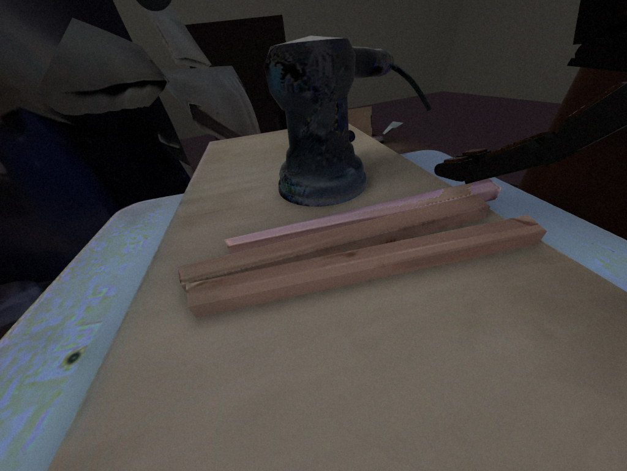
From where the picture was taken, pixel (x=507, y=410) is about 104 millimetres away.
The distance from the camera to the power sander at (x=316, y=176) comes out to 248 millimetres.
The distance of the power sander at (x=316, y=176) from pixel (x=88, y=414) is about 239 millimetres.
A string stretched from the wooden strip at (x=247, y=286) to pixel (x=517, y=375) would measure 162 millimetres.
From the camera's viewpoint, the farther of pixel (x=537, y=170) and pixel (x=88, y=414) is pixel (x=537, y=170).
